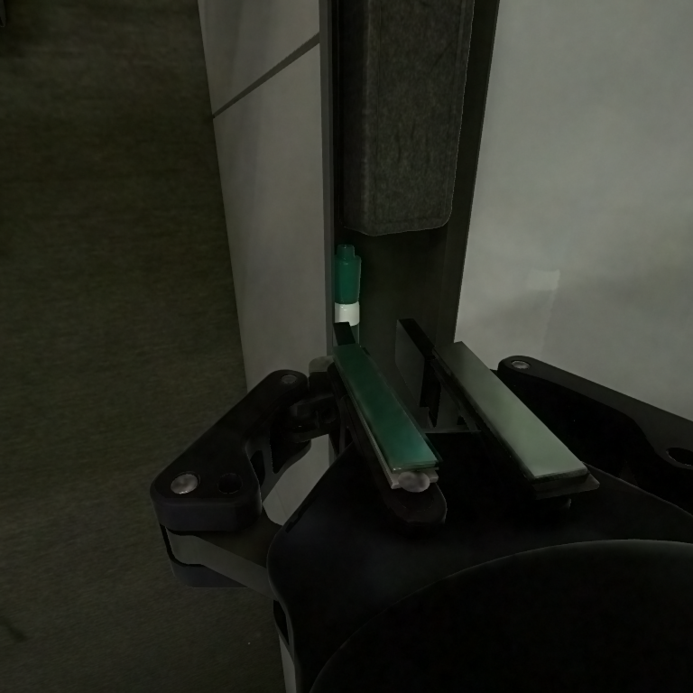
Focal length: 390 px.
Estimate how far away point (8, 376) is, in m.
1.02
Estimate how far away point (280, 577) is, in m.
0.07
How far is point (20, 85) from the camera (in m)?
0.80
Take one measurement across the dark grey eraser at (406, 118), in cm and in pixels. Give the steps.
Physical span: about 5.6 cm
Opposite edges: (336, 118), (462, 118)
Span in the image = 462 - 336 = 126 px
